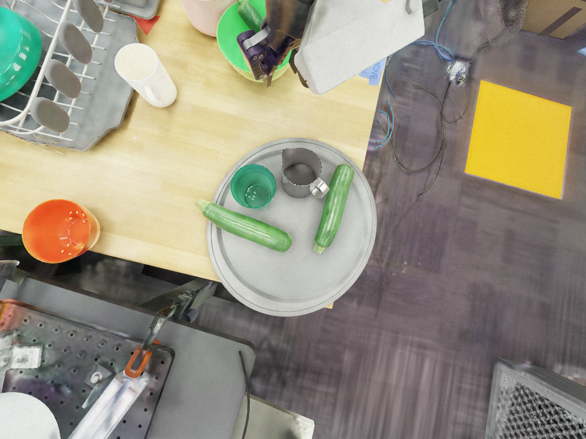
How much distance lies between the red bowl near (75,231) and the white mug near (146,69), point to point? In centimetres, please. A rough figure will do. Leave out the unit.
34
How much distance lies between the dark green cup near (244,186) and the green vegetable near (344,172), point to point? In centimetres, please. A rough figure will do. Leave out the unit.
19
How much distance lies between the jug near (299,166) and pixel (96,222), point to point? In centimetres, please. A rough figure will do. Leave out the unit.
39
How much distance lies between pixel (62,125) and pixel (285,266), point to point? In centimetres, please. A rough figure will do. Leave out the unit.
43
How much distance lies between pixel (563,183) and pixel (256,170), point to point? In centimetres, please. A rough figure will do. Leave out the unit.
186
